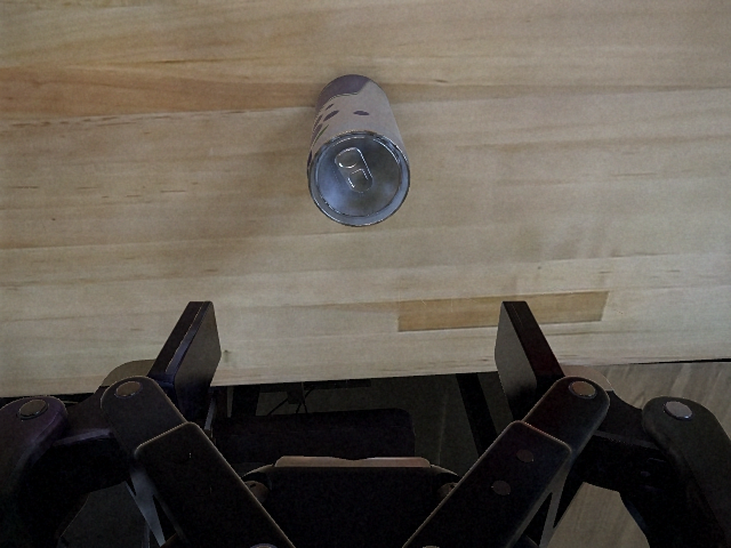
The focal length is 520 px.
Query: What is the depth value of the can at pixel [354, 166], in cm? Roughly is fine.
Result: approximately 26 cm
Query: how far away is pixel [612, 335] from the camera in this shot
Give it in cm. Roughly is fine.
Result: approximately 49 cm
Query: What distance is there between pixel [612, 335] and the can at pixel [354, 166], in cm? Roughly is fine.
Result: approximately 35 cm
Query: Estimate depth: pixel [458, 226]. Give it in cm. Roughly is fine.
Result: approximately 43 cm
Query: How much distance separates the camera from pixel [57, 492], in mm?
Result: approximately 115 mm
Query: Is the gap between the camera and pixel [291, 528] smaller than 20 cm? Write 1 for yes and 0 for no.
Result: 1
